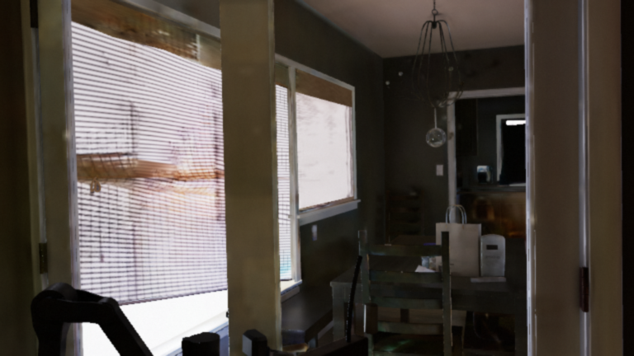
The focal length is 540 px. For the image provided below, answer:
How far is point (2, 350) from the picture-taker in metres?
1.581

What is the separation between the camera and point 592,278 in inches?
44.01

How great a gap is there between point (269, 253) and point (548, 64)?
2.313 ft

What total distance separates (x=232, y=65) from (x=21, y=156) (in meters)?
0.922

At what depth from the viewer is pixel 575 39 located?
1.118 m

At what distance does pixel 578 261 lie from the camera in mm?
1133

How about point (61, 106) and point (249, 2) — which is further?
point (61, 106)

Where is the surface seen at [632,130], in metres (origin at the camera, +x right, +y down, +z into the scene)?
(0.641, -0.096, 1.089)

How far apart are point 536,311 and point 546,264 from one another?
0.102 m

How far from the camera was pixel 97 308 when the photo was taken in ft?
3.002

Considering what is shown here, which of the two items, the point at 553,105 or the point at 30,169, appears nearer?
the point at 553,105

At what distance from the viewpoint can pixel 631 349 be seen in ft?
3.621

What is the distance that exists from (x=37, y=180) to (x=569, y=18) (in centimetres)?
152.7

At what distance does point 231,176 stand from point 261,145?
0.297ft

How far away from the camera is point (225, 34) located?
1113 millimetres

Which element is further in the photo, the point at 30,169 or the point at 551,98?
the point at 30,169

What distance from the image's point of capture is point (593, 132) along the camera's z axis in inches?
43.58

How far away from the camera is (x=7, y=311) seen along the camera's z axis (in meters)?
1.597

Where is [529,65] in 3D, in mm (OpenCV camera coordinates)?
(446, -236, 1125)

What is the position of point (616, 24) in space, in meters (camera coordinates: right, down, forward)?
(0.602, -0.310, 1.079)

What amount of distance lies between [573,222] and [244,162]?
70.3cm
